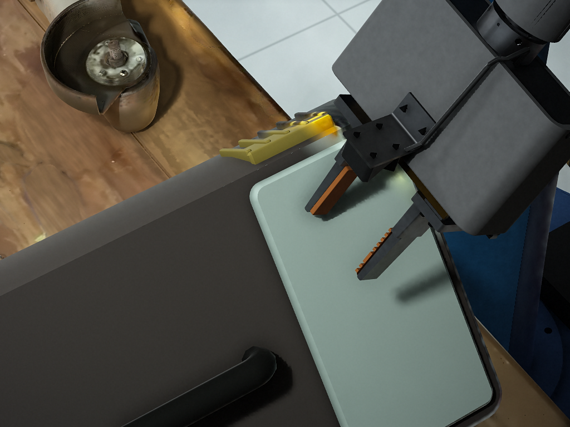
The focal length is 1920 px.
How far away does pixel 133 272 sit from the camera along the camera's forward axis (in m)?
1.11

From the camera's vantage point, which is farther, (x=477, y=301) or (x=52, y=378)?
(x=477, y=301)

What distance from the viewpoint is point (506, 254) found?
1.91m

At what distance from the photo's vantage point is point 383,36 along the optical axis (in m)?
1.08

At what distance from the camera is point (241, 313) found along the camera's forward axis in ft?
3.75

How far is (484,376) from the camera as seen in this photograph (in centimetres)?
121.2

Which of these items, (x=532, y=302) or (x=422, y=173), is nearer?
(x=422, y=173)

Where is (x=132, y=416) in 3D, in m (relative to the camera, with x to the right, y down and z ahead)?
(-0.089, 0.118, 1.115)

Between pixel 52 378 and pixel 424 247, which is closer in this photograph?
pixel 52 378

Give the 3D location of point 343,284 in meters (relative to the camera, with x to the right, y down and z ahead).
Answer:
(0.035, 0.043, 1.165)

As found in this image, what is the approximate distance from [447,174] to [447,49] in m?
0.07

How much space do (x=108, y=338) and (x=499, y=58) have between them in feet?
0.91

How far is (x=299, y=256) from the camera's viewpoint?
115.2cm

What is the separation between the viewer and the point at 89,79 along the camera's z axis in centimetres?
164.6

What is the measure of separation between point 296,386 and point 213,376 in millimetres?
56

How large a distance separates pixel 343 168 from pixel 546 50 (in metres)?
0.69

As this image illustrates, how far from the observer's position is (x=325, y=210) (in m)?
1.15
